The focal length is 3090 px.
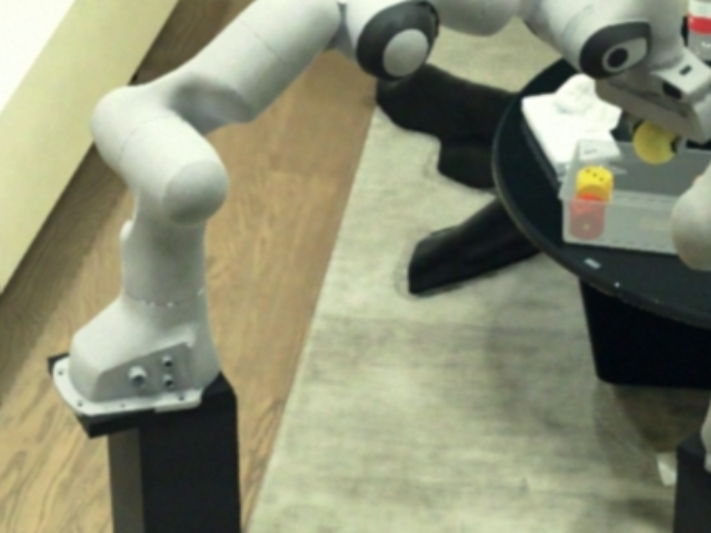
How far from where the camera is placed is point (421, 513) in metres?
4.56

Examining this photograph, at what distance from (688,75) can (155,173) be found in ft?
2.75

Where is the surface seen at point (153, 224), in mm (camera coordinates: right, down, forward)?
(-256, -53, 3909)

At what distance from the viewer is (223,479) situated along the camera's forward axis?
4.16 metres

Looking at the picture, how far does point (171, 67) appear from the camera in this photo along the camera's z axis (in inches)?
226.09

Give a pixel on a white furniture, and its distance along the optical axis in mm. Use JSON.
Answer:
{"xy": [55, 136], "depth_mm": 5079}

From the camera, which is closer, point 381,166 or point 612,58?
point 612,58

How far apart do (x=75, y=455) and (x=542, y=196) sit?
0.82m

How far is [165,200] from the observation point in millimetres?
3844

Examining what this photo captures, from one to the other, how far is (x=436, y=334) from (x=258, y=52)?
1165 millimetres

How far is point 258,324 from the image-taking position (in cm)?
500.8

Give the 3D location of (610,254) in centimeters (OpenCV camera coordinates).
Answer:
(36.2, -1.7, 438.8)

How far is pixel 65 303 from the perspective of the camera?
5.07 meters

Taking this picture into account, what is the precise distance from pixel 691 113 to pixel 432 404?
0.76 meters

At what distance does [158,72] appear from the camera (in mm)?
5727

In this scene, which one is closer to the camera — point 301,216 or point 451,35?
point 301,216

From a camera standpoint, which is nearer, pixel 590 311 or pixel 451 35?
pixel 590 311

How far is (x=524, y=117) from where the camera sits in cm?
472.3
